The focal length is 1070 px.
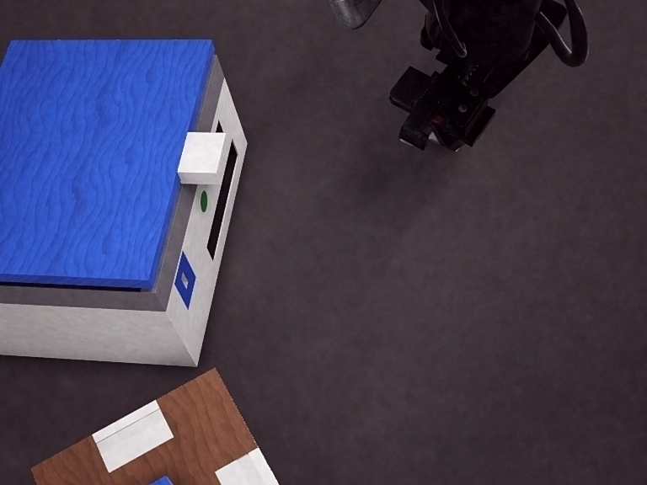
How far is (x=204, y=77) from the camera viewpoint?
0.673 m

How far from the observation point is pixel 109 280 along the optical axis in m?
0.598

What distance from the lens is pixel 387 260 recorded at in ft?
2.311

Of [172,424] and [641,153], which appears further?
[641,153]

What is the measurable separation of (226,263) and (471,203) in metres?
0.170

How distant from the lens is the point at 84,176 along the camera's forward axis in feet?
2.095

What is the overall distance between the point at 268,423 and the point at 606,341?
0.212 meters

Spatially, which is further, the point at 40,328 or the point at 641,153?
the point at 641,153

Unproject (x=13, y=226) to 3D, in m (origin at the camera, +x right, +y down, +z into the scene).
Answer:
(-0.182, -0.010, 0.626)

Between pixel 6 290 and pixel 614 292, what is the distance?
0.369 meters

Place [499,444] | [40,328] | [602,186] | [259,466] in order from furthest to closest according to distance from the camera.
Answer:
[602,186] → [40,328] → [499,444] → [259,466]

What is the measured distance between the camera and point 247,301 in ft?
2.309

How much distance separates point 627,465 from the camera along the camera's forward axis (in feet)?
1.986

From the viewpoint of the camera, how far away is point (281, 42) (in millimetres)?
827

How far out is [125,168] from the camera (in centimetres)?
63.7

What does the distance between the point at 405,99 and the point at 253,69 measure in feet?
0.670

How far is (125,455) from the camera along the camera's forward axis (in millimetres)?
534

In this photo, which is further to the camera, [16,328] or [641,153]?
[641,153]

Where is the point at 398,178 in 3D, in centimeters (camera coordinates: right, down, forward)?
(5.2, -4.4, 73.9)

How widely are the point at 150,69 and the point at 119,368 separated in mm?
193

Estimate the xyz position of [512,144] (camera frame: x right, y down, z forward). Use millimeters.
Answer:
(131, -68, 740)

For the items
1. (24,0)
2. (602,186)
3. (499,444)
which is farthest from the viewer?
(24,0)

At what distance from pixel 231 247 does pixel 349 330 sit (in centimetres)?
10.7
